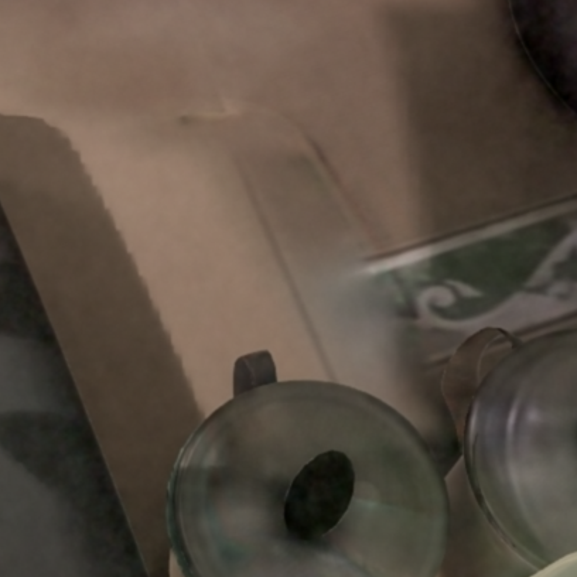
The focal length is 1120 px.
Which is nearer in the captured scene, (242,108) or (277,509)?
(277,509)

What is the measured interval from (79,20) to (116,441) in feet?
0.929

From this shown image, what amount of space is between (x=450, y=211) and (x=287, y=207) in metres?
0.099

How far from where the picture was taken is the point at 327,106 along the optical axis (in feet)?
2.310

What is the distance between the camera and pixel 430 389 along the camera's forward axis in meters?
0.623

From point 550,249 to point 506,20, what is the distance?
175mm

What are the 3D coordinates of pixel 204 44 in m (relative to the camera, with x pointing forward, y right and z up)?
(0.715, -0.054, 0.155)

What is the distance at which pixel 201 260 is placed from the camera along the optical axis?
2.112 ft

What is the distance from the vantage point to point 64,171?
0.660 meters

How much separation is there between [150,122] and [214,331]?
14.5cm

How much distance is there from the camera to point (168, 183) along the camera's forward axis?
2.182ft

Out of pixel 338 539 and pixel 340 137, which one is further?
pixel 340 137

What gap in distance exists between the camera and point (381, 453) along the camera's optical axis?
1.570ft

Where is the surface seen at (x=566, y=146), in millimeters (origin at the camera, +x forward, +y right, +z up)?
(711, 176, 90)

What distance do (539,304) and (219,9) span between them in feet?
0.920

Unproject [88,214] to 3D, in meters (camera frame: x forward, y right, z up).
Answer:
(0.649, -0.116, 0.043)

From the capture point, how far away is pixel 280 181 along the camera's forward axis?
2.213 feet

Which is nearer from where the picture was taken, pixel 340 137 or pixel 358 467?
pixel 358 467

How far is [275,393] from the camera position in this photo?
48.9 cm

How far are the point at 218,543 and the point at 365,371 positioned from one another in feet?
0.633

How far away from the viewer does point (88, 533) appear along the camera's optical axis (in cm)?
42.1
